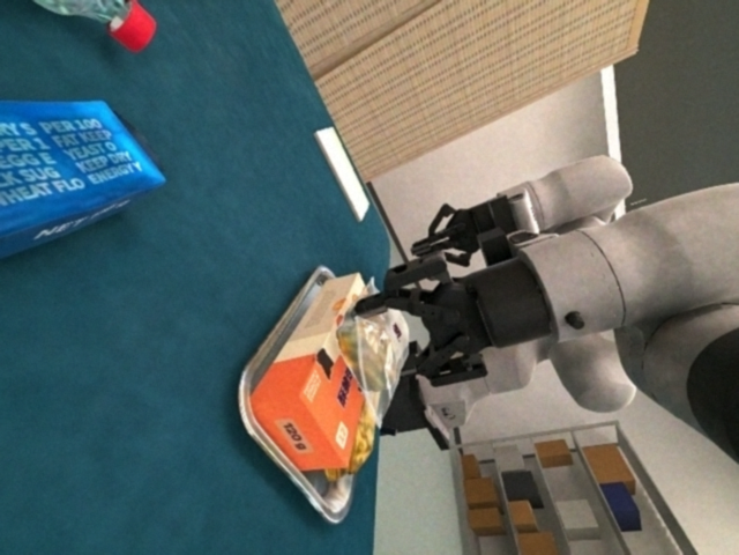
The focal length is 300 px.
(1) From the camera's point of view, is the spot at pixel <564, 362> or the clear food packet at <374, 343> farther away?
Solution: the spot at pixel <564, 362>
(2) From the camera's point of view, is the spot at pixel <418, 405> or the spot at pixel <442, 261> farther away?
Solution: the spot at pixel <418, 405>
(3) From the camera's point of view, is the spot at pixel <694, 352> or the spot at pixel <575, 243> farther away?
Solution: the spot at pixel <575, 243>
(4) Please compute the straight-line distance between the spot at pixel <418, 405> and the clear food packet at <374, 343>.
Solution: 452 millimeters
(5) What depth would a depth sensor at the camera report for the spot at pixel <573, 272>?
Solution: 226 millimeters
